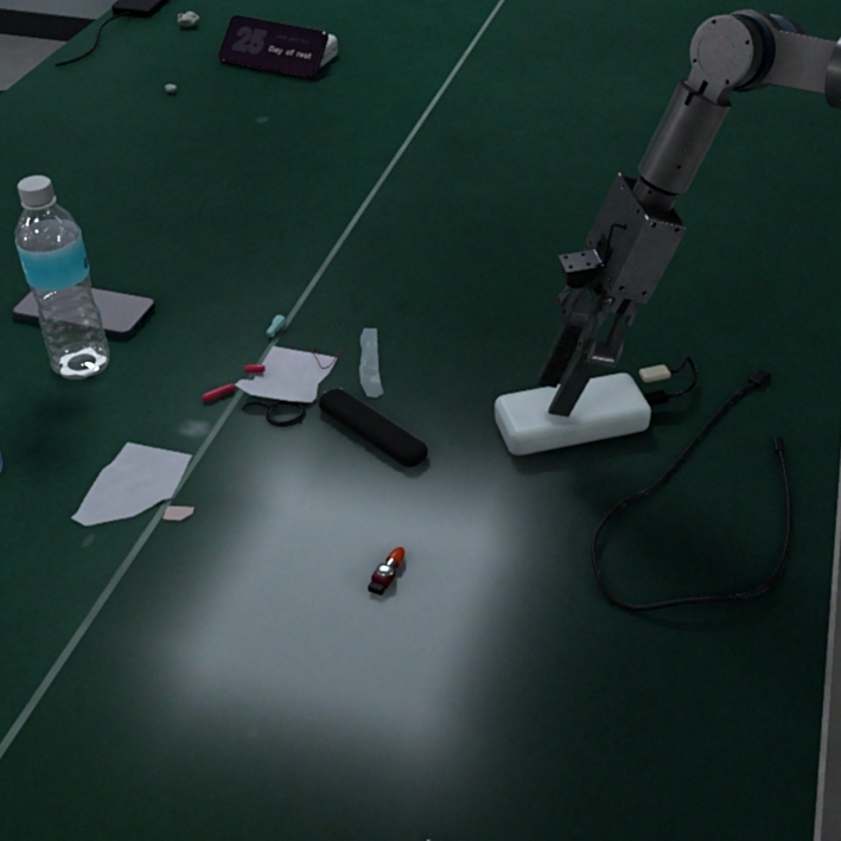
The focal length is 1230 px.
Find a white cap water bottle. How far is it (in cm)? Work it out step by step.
Position in the image: (39, 250)
Edge pixels: (33, 295), (90, 280)
Size in the image = √((90 − 33)² + (295 − 280)²) = 59 px
Real size ≈ 5.6 cm
Depth = focal length × real size ÷ size in the image = 1230 × 5.6 ÷ 59 = 116.7 cm
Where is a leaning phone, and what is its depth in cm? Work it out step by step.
Position in the image: (253, 37)
Edge pixels: (268, 72), (278, 22)
Size in the image = √((278 − 268)² + (72 − 22)²) = 51 px
Real size ≈ 8.1 cm
Depth = focal length × real size ÷ size in the image = 1230 × 8.1 ÷ 51 = 195.4 cm
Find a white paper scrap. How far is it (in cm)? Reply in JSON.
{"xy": [116, 494], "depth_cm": 116.5}
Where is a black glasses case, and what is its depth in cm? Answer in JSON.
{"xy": [387, 433], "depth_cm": 120.9}
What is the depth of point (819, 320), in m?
1.386
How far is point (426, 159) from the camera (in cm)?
167.5
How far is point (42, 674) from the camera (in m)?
1.004
